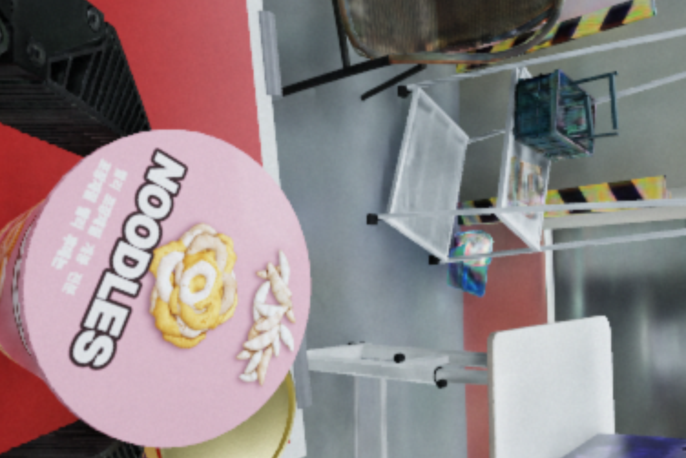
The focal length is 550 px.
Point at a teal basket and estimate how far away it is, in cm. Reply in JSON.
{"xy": [542, 121], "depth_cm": 164.1}
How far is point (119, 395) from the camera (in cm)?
13.8
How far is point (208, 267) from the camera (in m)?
0.159
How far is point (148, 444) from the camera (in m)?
0.143
